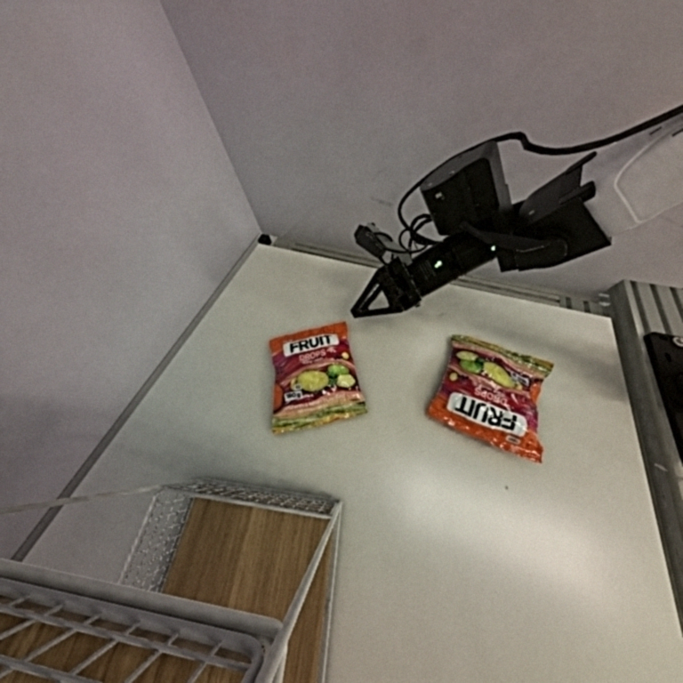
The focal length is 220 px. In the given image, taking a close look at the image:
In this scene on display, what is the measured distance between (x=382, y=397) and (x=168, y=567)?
0.340 m

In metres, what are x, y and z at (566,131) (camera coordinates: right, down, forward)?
(0.279, -0.262, 0.271)

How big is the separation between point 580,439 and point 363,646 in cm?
36.7

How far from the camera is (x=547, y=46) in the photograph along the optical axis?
8.89 inches

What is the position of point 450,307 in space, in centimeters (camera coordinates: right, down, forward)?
(20.7, -6.5, 41.4)

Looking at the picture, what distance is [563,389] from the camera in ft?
1.100

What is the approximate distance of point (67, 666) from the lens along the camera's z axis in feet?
0.214

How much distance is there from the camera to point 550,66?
0.235 meters

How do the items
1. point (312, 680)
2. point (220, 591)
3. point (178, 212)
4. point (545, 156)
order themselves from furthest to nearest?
point (178, 212), point (545, 156), point (220, 591), point (312, 680)

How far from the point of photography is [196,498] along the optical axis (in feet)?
0.931

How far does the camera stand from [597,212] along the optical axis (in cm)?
18.2

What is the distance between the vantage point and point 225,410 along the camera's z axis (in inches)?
13.64

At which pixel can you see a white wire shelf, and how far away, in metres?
[166, 612], 0.075 metres

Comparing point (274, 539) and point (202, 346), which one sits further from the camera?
point (202, 346)

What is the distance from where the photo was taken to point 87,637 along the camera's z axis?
0.223 ft

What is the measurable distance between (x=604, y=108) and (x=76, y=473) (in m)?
0.837

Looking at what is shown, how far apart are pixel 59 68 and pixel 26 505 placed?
0.397 metres

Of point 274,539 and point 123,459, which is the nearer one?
point 274,539
